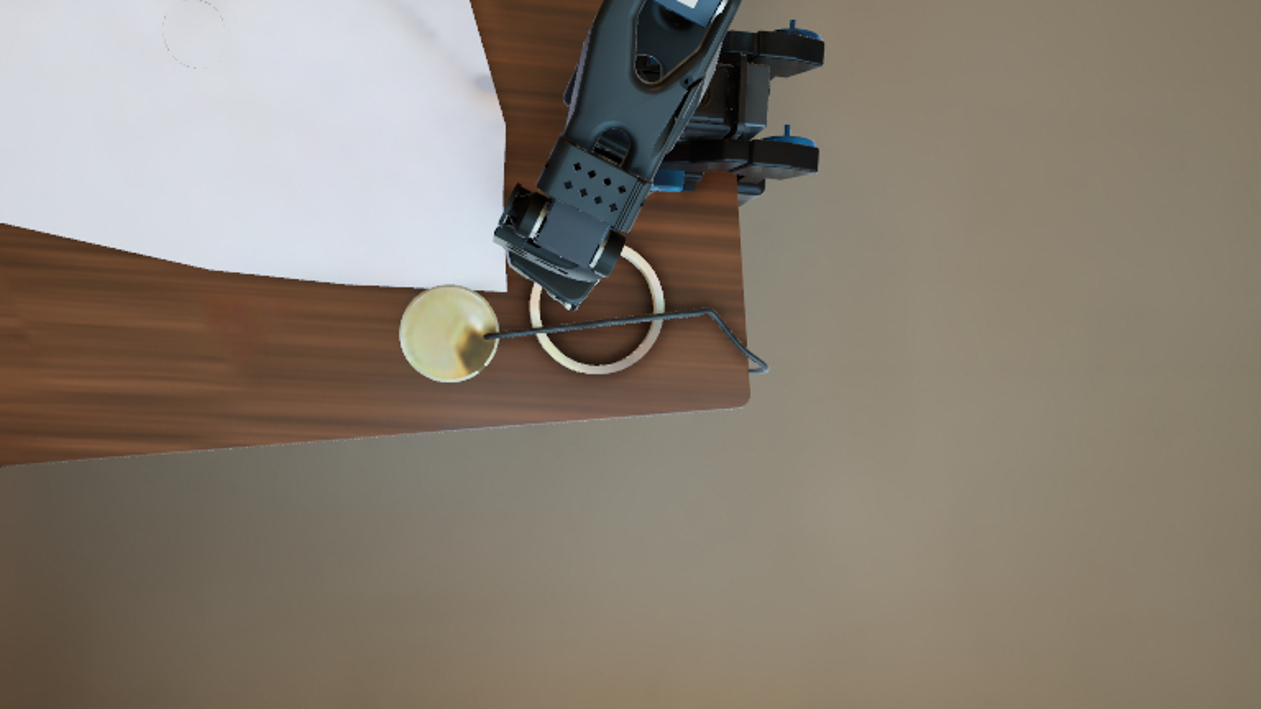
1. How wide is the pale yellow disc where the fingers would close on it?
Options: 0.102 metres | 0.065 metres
0.065 metres
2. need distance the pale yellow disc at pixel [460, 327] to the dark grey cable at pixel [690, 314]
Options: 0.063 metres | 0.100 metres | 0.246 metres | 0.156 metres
0.156 metres
